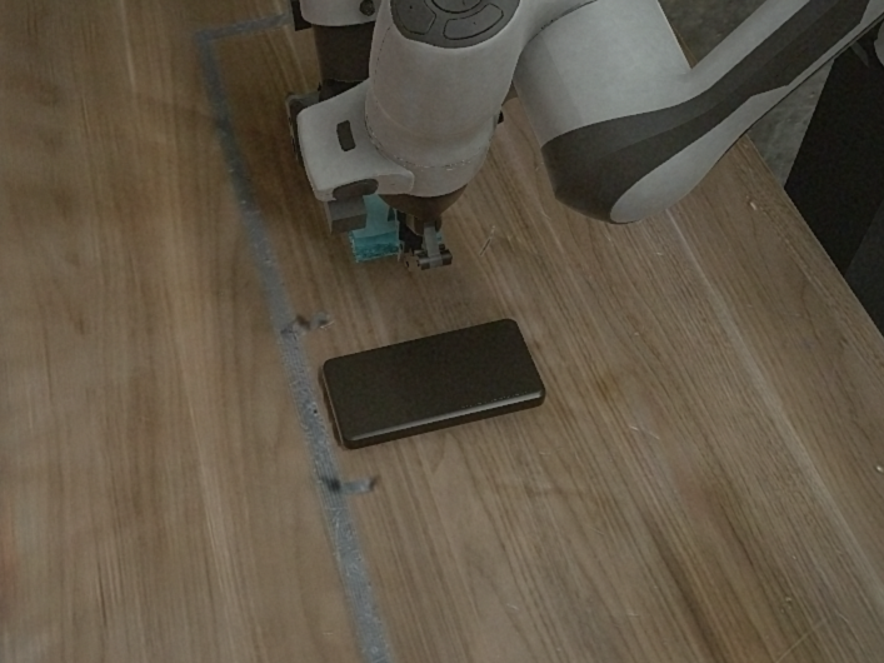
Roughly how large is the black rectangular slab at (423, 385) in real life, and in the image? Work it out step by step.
Physical size ≈ 16.9 cm
Edges: (331, 406), (533, 360)
Size in pixels = √((533 − 331)² + (406 − 360)²) = 207 px
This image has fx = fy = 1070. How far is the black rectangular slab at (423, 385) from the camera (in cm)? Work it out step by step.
Depth = focal length × physical size ÷ size in pixels = 1070 × 16.9 ÷ 207 = 87.4 cm
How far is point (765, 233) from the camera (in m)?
0.95
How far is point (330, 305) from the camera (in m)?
0.94
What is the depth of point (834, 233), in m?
1.18
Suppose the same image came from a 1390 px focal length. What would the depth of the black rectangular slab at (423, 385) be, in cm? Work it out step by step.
Depth = focal length × physical size ÷ size in pixels = 1390 × 16.9 ÷ 207 = 113.5 cm
